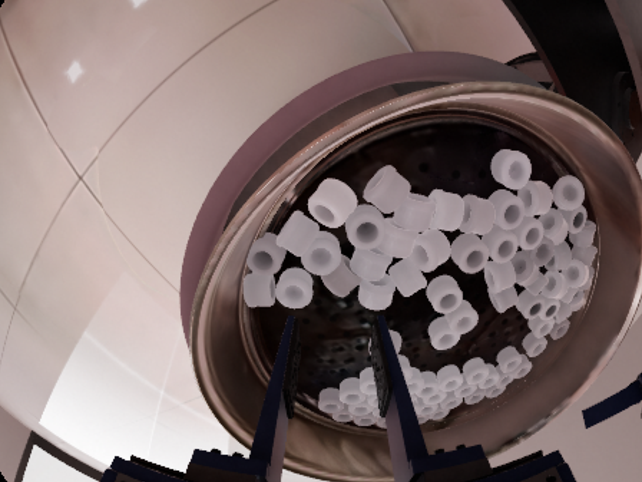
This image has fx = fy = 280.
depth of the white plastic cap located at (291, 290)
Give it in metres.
0.177
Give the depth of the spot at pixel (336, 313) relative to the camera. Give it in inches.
7.9
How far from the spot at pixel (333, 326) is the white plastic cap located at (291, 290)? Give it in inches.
2.0
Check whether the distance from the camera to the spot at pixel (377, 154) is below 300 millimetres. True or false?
true
